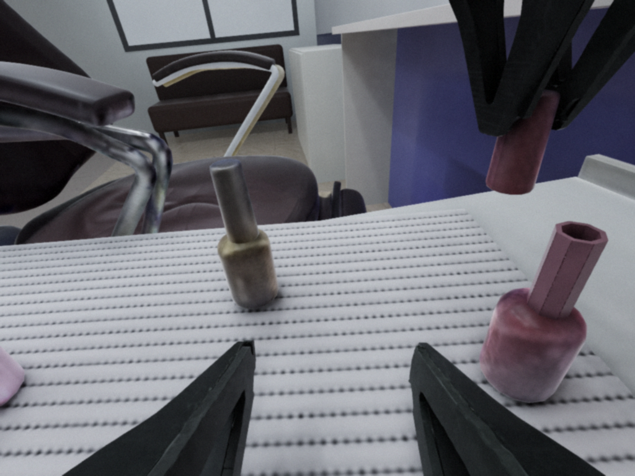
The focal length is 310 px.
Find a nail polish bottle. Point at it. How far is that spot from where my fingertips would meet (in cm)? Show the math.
Where the fingertips would meet: pixel (331, 358), depth: about 9.7 cm
Nail polish bottle: pixel (253, 268), depth: about 15.2 cm
Forward = object depth - fingertip depth = 15.2 - 9.7 = 5.5 cm
Right of the fingertips: about -3.6 cm
Down from the fingertips: about -2.3 cm
Total distance = sqrt(forward^2 + right^2 + down^2) = sqrt(5.5^2 + (-3.6)^2 + (-2.3)^2) = 7.0 cm
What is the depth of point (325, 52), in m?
1.74
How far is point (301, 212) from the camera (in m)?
0.51
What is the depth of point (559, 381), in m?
0.11
